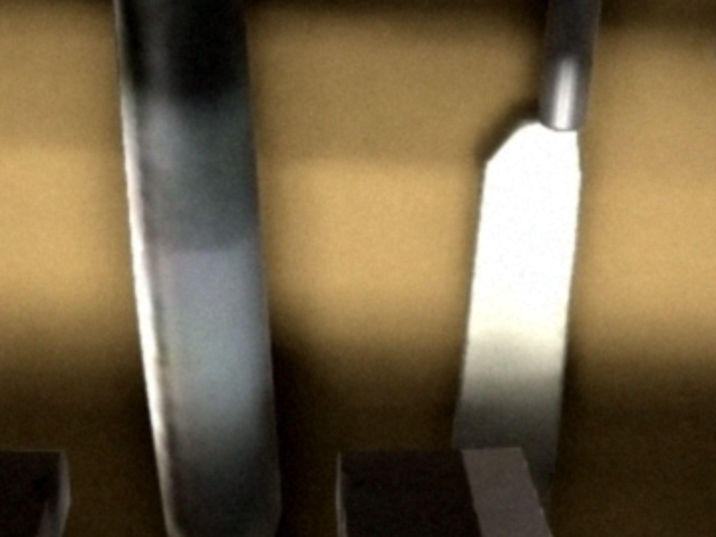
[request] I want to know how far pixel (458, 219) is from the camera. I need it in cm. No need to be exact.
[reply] I'd say 17 cm.
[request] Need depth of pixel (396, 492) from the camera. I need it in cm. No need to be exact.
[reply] Maybe 12 cm.
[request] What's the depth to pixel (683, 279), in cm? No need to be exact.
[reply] I'd say 17 cm.
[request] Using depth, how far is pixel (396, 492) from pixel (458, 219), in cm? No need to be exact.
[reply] The distance is about 6 cm.
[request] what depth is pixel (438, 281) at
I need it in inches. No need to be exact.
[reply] The depth is 7 in.
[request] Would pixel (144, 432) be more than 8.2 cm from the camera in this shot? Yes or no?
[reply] Yes
